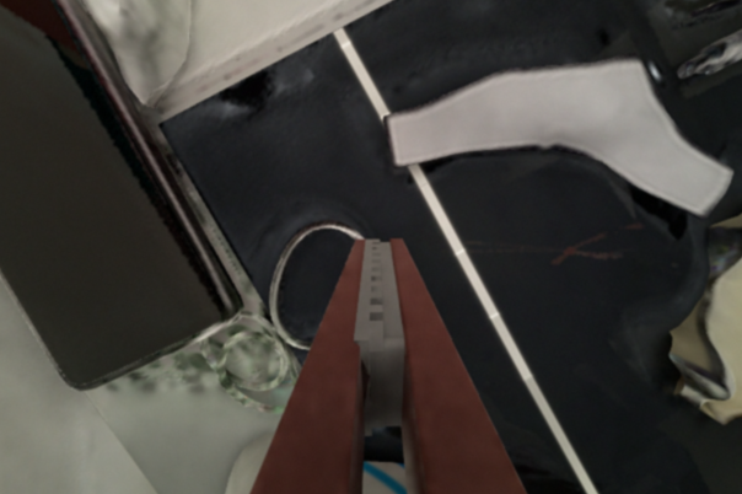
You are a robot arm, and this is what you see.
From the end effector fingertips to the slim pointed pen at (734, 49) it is 18.1 centimeters.
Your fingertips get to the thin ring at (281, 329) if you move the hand 4.3 centimeters to the left, 3.9 centimeters down and 2.2 centimeters forward.
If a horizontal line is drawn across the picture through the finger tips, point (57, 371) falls below it.
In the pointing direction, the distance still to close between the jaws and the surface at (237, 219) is 4.3 centimeters.
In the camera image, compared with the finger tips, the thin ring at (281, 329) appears lower.
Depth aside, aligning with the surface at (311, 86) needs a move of 2.8 centimeters to the left and 5.9 centimeters up.
